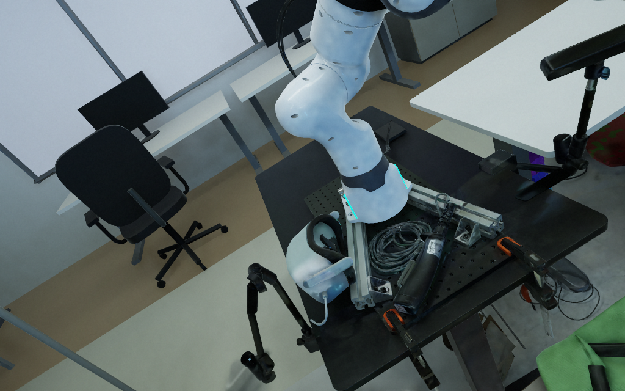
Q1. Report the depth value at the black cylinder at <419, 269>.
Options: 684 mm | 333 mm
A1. 684 mm

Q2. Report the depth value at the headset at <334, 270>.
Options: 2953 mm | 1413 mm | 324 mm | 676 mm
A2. 676 mm

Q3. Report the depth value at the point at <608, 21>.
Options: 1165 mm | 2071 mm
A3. 1165 mm

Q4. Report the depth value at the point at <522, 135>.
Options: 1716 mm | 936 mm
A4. 936 mm

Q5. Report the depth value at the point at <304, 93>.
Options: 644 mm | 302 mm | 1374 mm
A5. 644 mm

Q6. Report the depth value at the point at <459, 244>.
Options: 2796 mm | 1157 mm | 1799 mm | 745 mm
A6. 745 mm

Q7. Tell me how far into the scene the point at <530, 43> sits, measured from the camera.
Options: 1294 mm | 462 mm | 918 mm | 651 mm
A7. 1294 mm

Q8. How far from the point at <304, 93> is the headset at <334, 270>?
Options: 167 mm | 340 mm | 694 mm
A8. 340 mm

